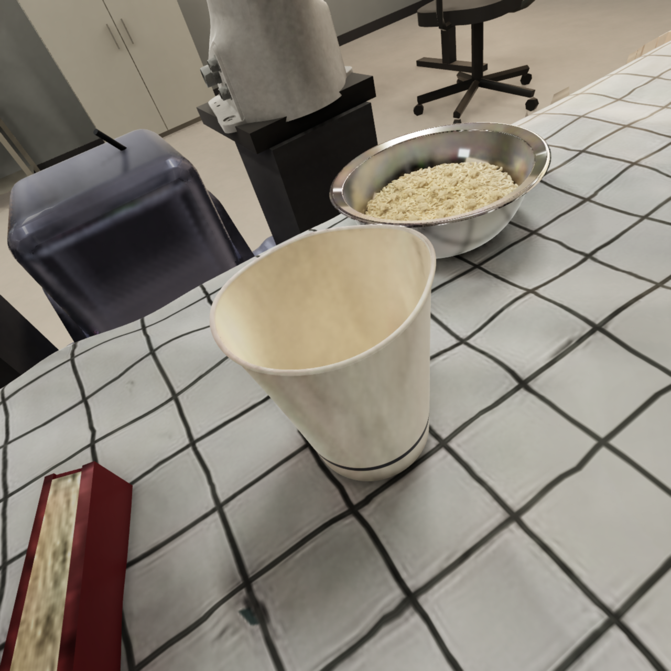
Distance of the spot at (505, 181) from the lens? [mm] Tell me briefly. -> Around 274 mm.
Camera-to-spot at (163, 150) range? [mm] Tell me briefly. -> Roughly 471 mm.
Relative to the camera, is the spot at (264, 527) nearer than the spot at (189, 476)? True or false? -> True
